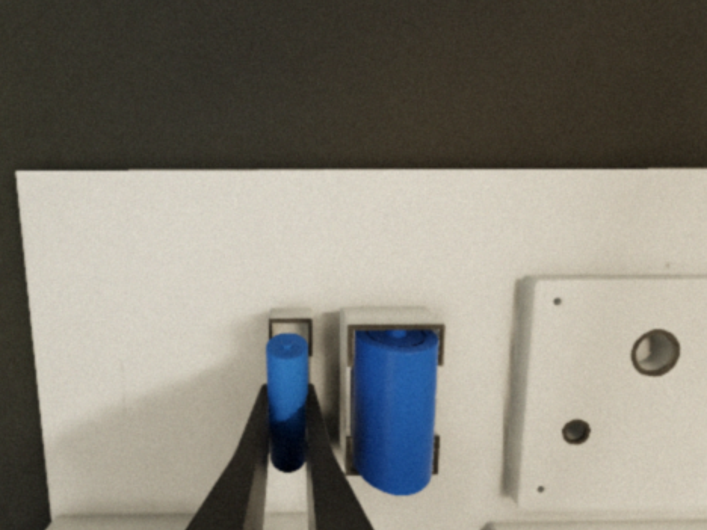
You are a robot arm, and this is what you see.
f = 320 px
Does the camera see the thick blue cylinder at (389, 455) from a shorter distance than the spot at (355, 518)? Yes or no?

No.

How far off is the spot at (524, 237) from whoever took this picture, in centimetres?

15.9 cm.

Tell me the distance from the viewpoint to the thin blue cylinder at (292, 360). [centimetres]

10.7 cm.

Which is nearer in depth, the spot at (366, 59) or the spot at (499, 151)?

The spot at (366, 59).

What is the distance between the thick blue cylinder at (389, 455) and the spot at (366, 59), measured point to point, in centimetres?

16.1 cm.

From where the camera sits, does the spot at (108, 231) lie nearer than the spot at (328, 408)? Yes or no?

Yes.

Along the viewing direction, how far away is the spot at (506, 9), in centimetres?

14.0 cm.

